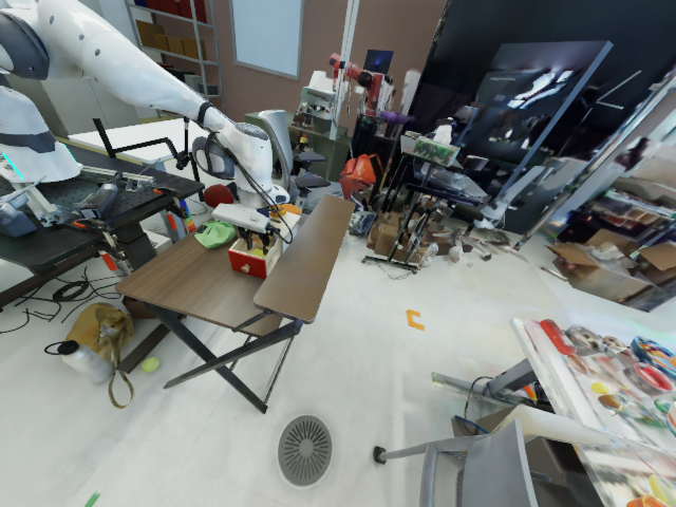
> how far is it the flask located at (95, 368) to the spot at (210, 356)
Answer in meters. Round it. Reply in plain English.
Straight line: 0.60 m.
> Is the flask located at (95, 368) nearer to the point the photo was taken from than the spot at (210, 356)? Yes or no?
No
> What depth would a depth sensor at the camera report for the spot at (190, 321)? Answer in meters. Round it. Reply in plain English.
1.25 m or so.
> the camera and the spot at (154, 434) less than 0.4 m apart? Yes or no?
No
> Which one is more distant from the lens: the spot at (62, 329) or the spot at (15, 404)? Reply in plain English.
Looks like the spot at (62, 329).
> Less than 2 m between the lens and the spot at (378, 410)? Yes or no?
Yes
> Looking at this photo, what's the depth of the spot at (81, 502)? Answer in meters. Round it. Reply in plain English.
The camera is 0.73 m from the spot at (81, 502).
> If I drew a straight line from the spot at (378, 410) to the spot at (81, 502), how long would it be? Answer in meters. Round it. Reply in plain English.
1.13 m or so.
